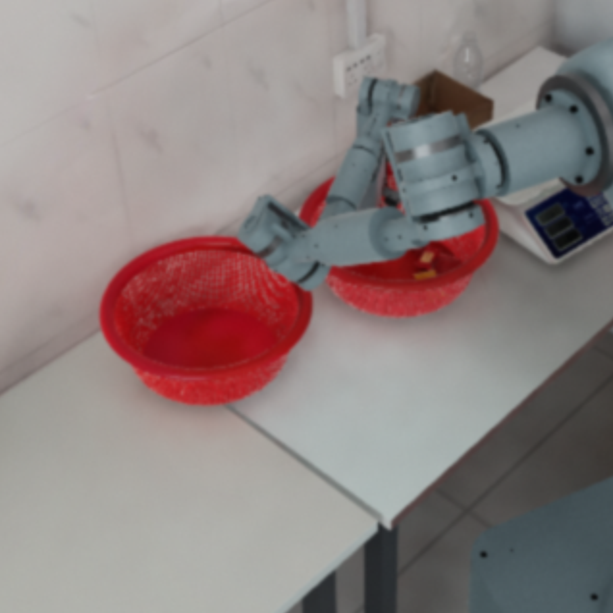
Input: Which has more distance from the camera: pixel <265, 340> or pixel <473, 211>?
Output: My answer is pixel <265, 340>.
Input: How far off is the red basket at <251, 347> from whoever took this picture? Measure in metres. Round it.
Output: About 2.3 metres from the camera.
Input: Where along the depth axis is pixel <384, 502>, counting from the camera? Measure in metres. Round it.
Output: I'd estimate 2.1 metres.
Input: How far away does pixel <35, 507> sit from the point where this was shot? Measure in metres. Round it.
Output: It's about 2.1 metres away.
